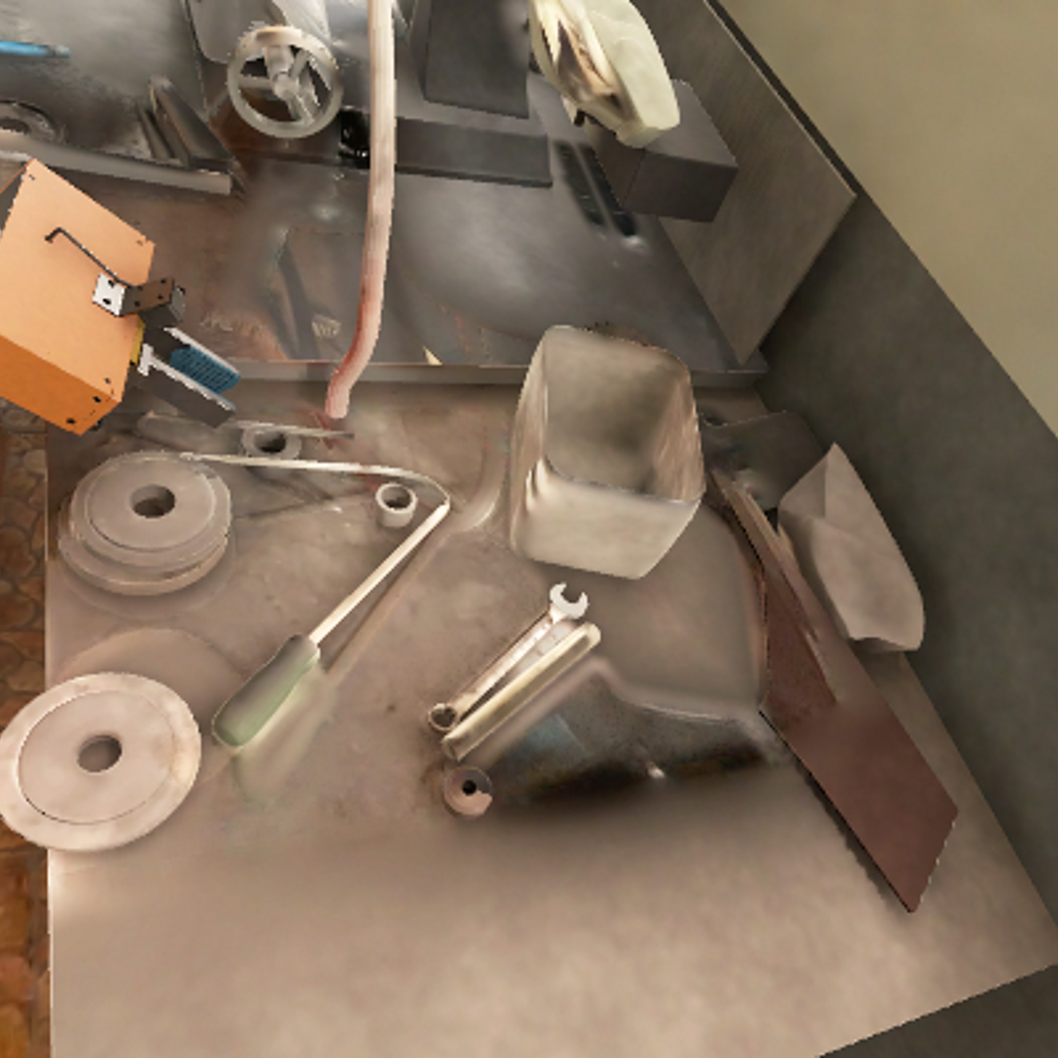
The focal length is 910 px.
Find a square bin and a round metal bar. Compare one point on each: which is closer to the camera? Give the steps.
Square bin: pixel (612, 421), depth ≈ 82.0 cm
Round metal bar: pixel (480, 726), depth ≈ 59.9 cm
Comparison: 59.9 < 82.0
Closer to the camera: round metal bar
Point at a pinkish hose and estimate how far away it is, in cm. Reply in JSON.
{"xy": [382, 212], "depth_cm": 64.1}
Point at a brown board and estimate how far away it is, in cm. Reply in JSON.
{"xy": [892, 821], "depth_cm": 65.4}
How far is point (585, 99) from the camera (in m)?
0.79
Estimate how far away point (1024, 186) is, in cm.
66.6
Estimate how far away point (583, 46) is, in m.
0.78
